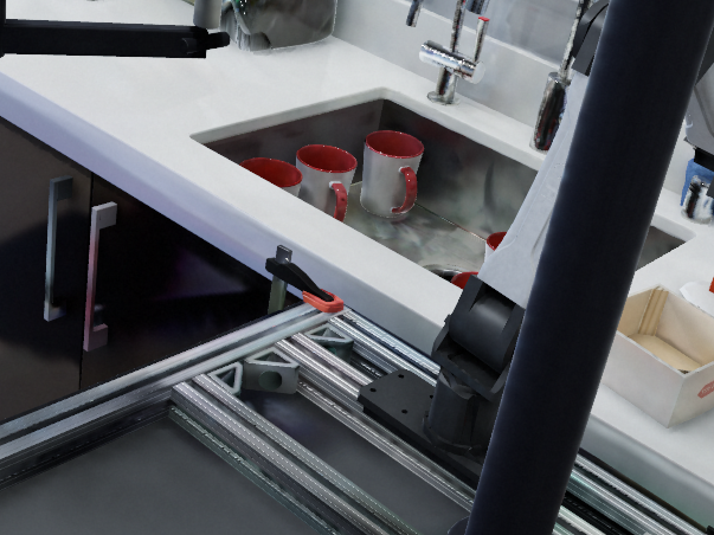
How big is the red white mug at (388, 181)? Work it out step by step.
Physical size ≈ 13.5 cm
Opposite edges: (383, 216), (396, 131)
Size in pixels = √((396 − 383)² + (216 − 131)²) = 86 px
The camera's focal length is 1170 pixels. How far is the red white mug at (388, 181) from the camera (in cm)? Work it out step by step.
Distance = focal length × physical size / size in pixels = 1170 × 13.5 / 86 = 183.7 cm
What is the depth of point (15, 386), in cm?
181.4
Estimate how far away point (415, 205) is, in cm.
186.1
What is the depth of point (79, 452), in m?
1.00
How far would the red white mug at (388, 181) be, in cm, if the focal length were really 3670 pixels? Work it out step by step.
Distance = focal length × physical size / size in pixels = 3670 × 13.5 / 86 = 576.1 cm
